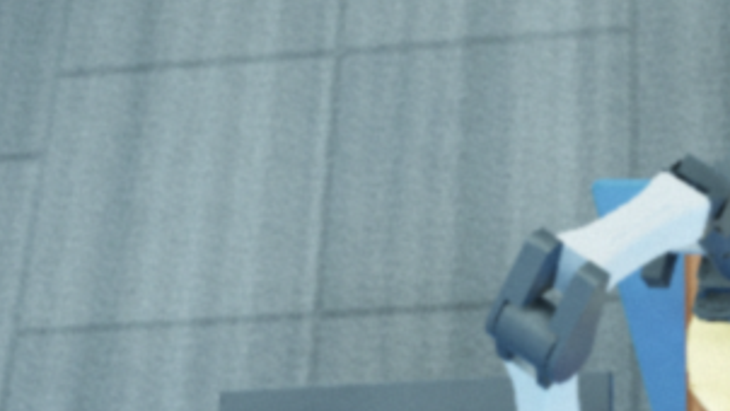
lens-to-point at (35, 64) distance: 12.5 feet.
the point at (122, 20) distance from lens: 12.5 feet.
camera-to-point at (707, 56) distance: 11.5 feet.
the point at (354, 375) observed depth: 11.0 feet.
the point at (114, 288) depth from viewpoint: 11.6 feet.
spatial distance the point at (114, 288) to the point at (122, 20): 1.8 feet.
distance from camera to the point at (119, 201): 11.9 feet.
